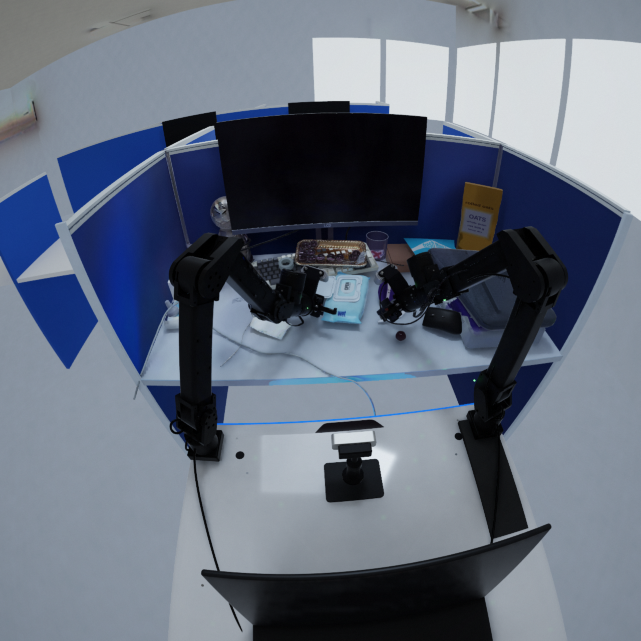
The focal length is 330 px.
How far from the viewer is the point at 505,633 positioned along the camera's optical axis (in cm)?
29.8

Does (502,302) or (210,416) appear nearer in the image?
(210,416)

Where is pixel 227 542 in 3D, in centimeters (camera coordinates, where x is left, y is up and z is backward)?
(16.8, -40.1, -47.9)

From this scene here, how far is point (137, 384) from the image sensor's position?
0.775m

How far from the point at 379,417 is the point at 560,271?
47.7 cm

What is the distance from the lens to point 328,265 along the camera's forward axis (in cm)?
104.5

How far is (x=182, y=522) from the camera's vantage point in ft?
1.666

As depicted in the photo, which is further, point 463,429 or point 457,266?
point 463,429

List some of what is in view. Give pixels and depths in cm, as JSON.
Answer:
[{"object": "gold tray", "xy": [308, 246], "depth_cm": 108.4}, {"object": "black rounded block", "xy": [436, 316], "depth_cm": 86.5}]

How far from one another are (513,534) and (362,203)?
95.8cm

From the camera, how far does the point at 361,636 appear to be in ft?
1.078

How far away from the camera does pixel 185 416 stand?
1.816 feet

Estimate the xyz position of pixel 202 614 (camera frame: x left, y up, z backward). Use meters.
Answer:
(0.199, -0.495, -0.364)

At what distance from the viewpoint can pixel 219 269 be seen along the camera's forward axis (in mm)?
486

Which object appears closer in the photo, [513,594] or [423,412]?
[513,594]

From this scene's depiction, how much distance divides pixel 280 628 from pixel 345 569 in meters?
0.154

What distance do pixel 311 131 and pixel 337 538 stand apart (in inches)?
38.32

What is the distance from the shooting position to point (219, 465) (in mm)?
606
